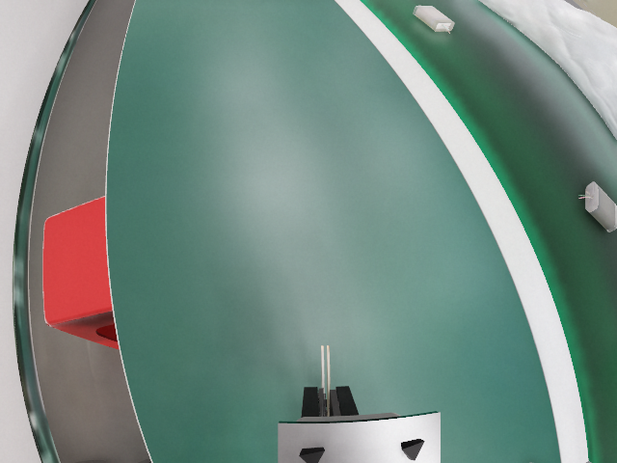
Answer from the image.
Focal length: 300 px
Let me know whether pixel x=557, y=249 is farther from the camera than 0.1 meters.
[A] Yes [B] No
A
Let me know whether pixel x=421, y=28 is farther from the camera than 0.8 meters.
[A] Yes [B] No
B
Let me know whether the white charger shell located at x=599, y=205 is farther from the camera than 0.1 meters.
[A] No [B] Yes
B
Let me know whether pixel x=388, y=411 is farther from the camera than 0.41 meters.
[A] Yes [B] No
B
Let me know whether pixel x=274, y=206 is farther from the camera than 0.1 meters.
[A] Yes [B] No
A
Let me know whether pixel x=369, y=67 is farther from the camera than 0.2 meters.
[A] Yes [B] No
A
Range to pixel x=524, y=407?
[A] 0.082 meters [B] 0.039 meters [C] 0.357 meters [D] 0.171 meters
D
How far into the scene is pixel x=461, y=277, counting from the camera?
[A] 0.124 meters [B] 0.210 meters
B
